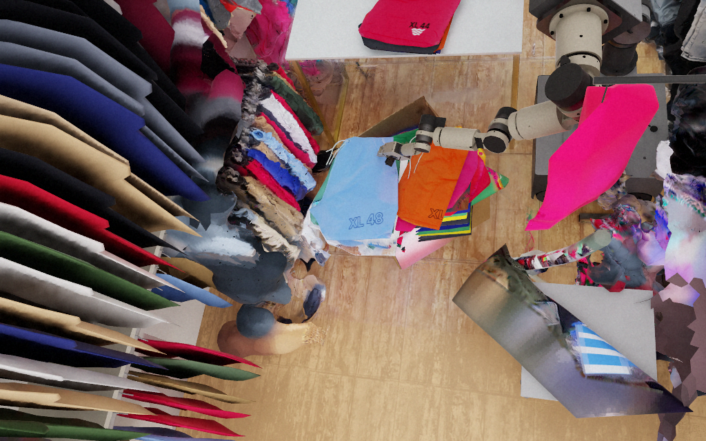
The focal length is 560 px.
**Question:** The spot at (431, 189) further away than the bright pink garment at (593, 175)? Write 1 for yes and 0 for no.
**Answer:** 1

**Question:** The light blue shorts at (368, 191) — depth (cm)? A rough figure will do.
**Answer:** 214

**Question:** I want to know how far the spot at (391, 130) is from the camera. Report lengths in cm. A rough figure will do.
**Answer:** 255

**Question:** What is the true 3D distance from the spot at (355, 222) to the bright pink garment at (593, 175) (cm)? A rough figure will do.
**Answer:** 91

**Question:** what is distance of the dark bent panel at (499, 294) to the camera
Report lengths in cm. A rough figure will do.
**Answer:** 197

